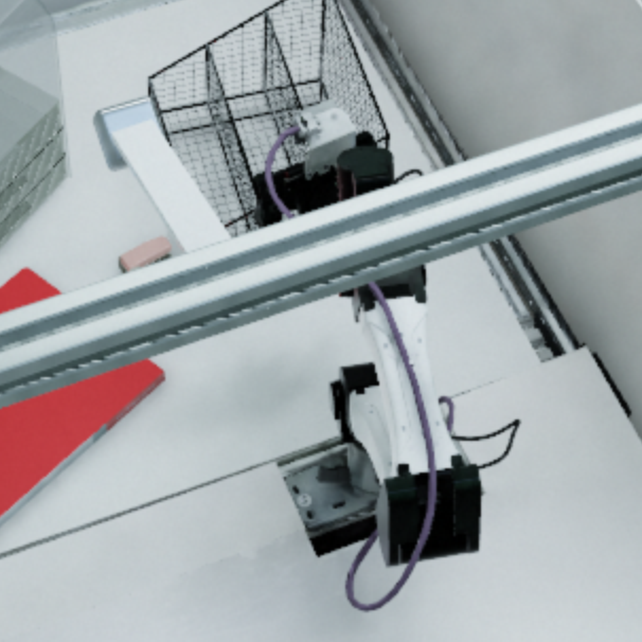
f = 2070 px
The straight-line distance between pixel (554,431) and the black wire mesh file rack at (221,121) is 0.58 m.
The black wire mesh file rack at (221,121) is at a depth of 2.59 m.
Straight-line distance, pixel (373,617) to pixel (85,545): 0.33 m.
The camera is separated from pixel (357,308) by 2.05 m.
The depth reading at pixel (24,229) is 2.54 m.
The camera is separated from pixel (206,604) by 2.27 m.
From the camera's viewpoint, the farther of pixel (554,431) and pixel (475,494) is pixel (554,431).
